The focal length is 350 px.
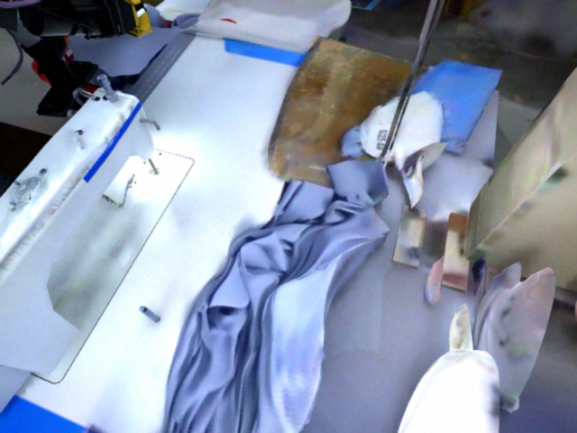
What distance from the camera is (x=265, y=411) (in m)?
0.469

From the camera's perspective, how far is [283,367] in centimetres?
45.9

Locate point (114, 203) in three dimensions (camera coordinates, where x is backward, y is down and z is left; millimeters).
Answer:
(-777, -29, 382)

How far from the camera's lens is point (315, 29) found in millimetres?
1137

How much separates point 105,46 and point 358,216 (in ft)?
3.656

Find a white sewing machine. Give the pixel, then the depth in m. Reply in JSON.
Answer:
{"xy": [95, 208], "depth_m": 0.781}

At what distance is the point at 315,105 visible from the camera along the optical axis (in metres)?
0.901

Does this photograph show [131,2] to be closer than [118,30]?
No

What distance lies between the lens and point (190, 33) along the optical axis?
1.094 metres

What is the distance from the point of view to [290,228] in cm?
70.9

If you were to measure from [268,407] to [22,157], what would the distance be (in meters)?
1.316

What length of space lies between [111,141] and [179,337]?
1.190 ft

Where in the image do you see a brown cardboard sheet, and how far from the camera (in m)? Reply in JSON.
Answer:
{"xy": [365, 84], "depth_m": 0.944}

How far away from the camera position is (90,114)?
0.620 metres

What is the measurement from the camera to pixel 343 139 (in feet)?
2.769

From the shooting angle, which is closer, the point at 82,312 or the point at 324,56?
the point at 82,312

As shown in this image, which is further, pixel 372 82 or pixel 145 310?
pixel 372 82

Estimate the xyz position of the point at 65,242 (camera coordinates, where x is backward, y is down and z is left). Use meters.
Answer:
(-0.562, 0.041, 0.355)

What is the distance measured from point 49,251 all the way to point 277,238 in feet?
1.241
